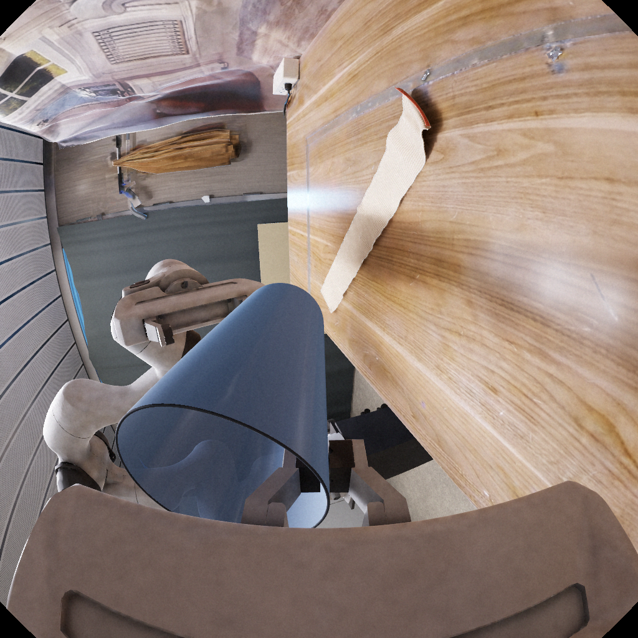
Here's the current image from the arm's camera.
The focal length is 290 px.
depth of the white power outlet box at pixel (288, 71): 0.585 m
the beige cloth strip at pixel (410, 141) observed depth: 0.296 m
pixel (508, 244) depth estimate: 0.209 m
pixel (12, 281) range from camera: 1.012 m
pixel (30, 480) depth (from camera): 0.849 m
pixel (519, 432) depth (from camera): 0.213 m
pixel (482, 114) z-depth: 0.192 m
